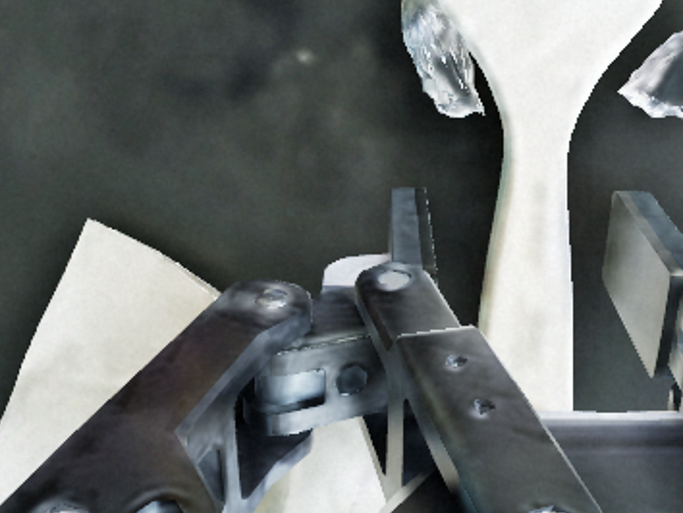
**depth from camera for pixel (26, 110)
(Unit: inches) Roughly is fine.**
7 inches.

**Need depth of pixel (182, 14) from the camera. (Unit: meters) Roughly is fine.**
0.17 meters.

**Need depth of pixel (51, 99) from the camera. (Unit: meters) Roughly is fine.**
0.18 meters.

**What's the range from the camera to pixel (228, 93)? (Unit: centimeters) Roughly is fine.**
18 centimeters.

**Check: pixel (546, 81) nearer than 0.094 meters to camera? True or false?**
False.

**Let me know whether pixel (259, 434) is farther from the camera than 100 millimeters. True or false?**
True.

